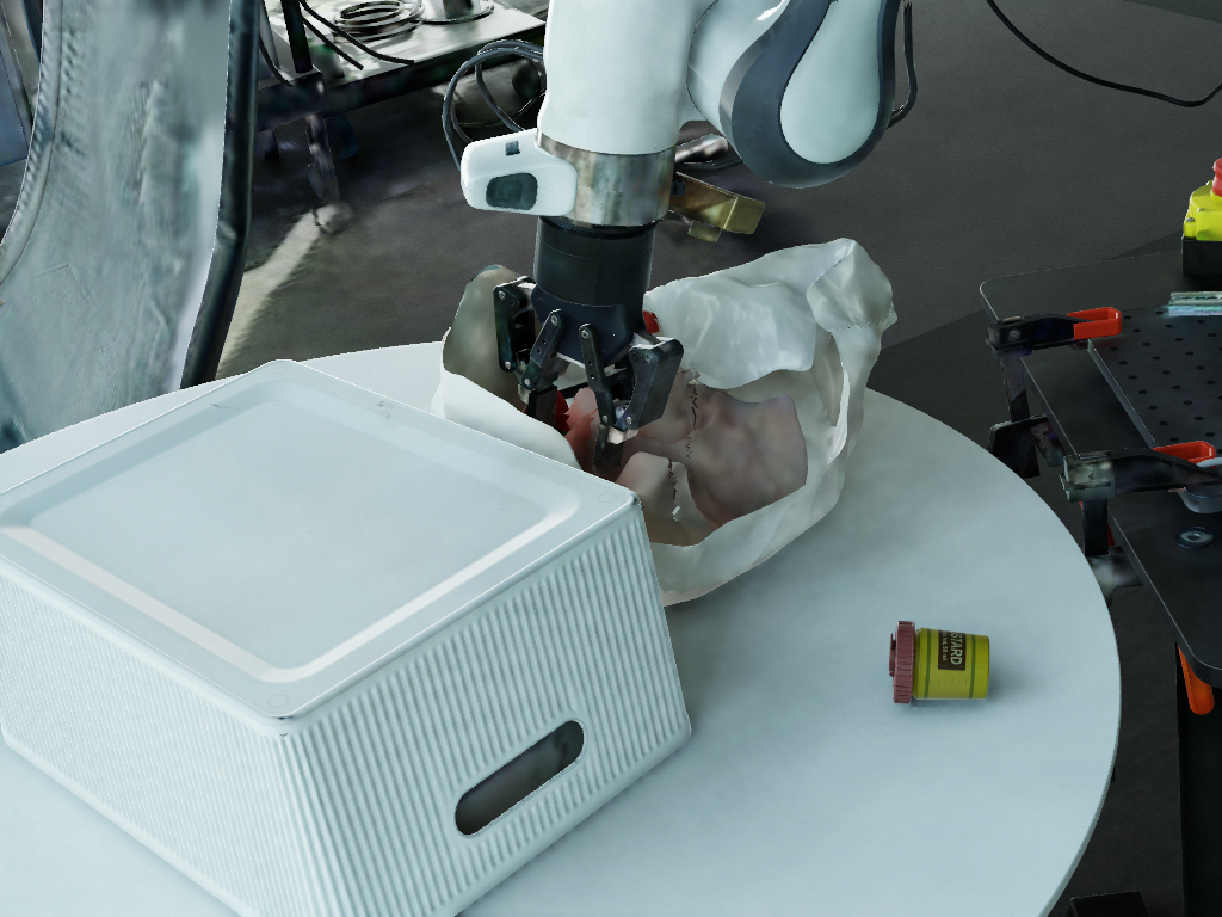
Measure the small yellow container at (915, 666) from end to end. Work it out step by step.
Actual size ≈ 5.8 cm
Opposite edges: (889, 661), (989, 667)
Size in the image = sqrt((989 - 889)^2 + (667 - 661)^2) = 100 px
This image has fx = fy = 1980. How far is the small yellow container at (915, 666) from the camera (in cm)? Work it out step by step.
Distance = focal length * actual size / size in the image = 1980 * 5.8 / 100 = 114.8 cm
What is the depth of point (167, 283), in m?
2.31
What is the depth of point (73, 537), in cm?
117.1
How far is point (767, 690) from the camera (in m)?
1.21
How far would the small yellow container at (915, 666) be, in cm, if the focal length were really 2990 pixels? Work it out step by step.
Distance = focal length * actual size / size in the image = 2990 * 5.8 / 100 = 173.4 cm
